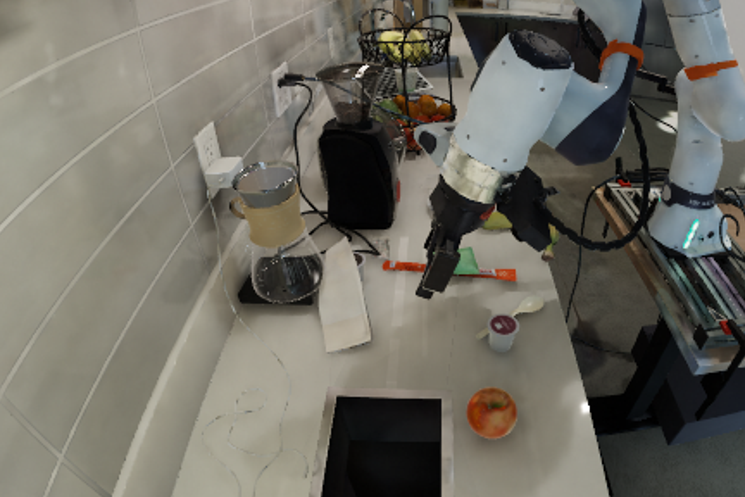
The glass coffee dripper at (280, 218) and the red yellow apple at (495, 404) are 0.421 metres apart.
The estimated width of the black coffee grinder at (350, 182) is 0.149 metres.
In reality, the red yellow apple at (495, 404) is 0.065 metres wide.
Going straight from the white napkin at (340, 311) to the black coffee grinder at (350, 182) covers 0.283 metres.
